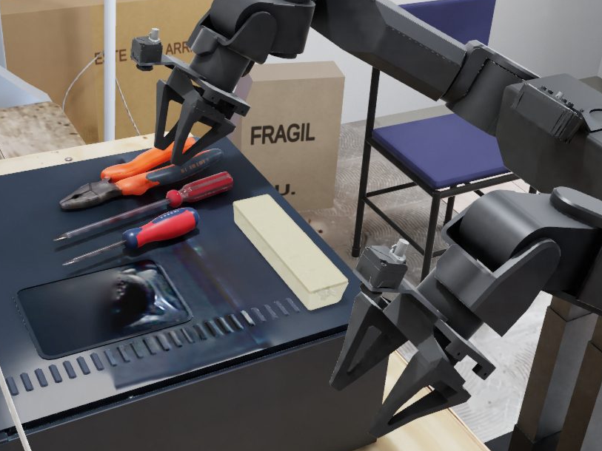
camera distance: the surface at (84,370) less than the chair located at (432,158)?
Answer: yes
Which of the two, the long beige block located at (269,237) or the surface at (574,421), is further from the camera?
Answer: the surface at (574,421)
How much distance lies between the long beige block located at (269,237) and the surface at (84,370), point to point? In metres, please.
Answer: 0.25 m
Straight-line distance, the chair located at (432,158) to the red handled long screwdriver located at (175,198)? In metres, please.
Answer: 1.66 m
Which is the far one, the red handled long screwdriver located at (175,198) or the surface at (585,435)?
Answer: the surface at (585,435)
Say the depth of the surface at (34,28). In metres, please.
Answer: 2.68 m
